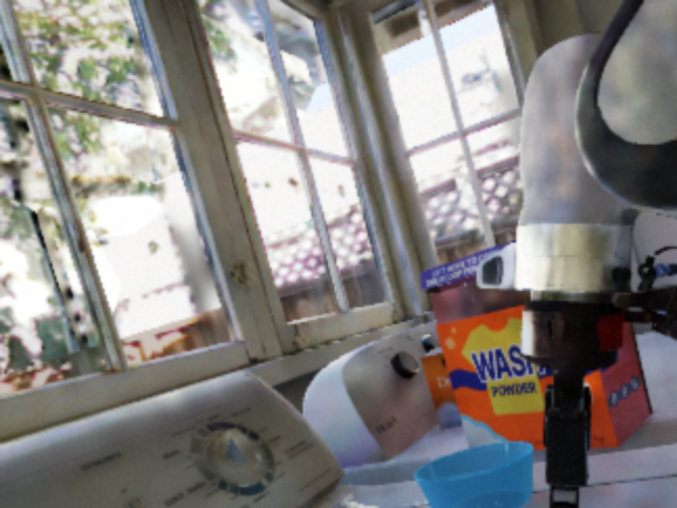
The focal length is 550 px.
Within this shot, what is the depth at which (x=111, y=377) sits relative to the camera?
35.63 inches

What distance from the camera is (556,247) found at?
1.170 feet

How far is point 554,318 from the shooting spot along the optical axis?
0.358 m

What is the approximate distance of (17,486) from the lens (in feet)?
1.654

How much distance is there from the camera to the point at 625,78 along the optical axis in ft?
0.831

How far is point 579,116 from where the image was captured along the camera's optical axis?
0.285 metres

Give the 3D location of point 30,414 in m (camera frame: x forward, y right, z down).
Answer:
(0.807, -0.366, 0.215)

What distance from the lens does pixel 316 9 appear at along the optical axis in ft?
5.754

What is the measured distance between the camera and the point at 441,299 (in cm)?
70.6

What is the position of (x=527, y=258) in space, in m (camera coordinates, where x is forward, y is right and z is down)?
(0.376, 0.139, 0.003)

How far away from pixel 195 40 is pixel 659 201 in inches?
45.98

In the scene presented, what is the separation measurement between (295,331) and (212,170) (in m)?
0.359
